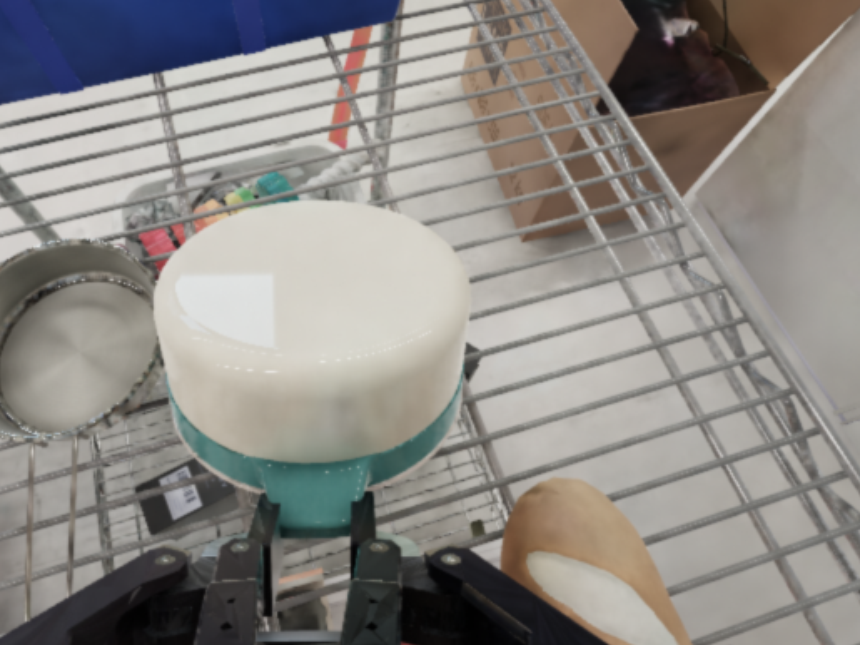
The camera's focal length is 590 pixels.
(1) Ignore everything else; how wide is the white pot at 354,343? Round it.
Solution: about 11cm
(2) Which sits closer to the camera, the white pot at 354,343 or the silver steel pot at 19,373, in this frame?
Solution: the white pot
